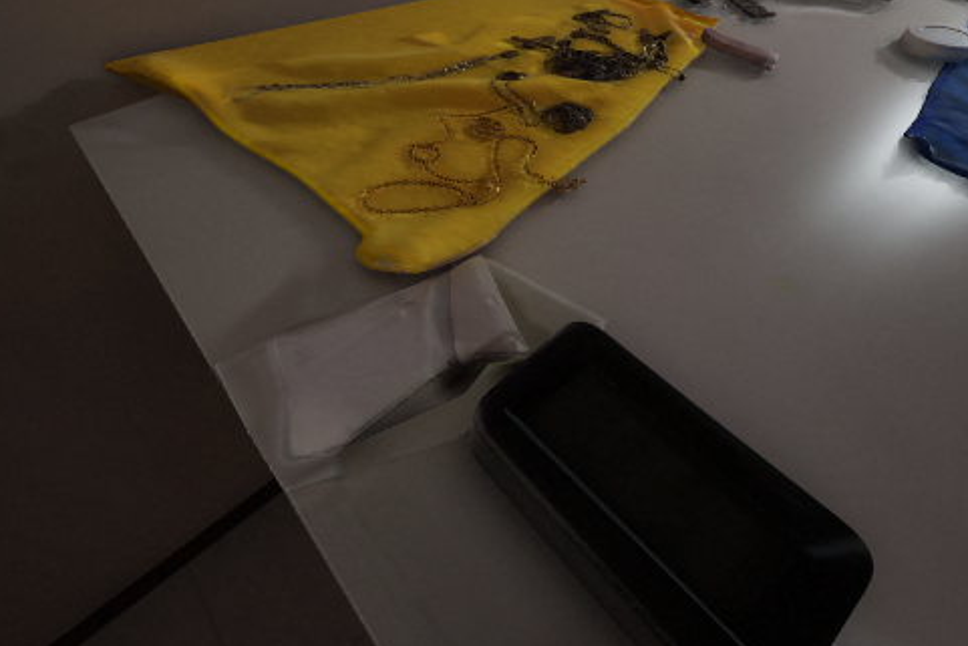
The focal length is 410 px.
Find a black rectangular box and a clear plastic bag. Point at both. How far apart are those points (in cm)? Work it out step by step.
Black rectangular box: pixel (675, 524), depth ≈ 11.1 cm
Clear plastic bag: pixel (393, 359), depth ≈ 16.2 cm
Offset in the image plane ≈ 9.3 cm
Depth offset = 16.2 − 11.1 = 5.1 cm
Total distance = √(offset in the image plane² + depth offset²) = √(9.3² + 5.1²) = 10.6 cm
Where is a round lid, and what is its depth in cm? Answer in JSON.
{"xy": [954, 49], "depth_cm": 29.2}
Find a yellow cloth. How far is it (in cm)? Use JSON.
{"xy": [349, 143], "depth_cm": 22.8}
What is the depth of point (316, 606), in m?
0.811
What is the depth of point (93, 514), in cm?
56.4
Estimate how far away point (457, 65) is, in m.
0.270
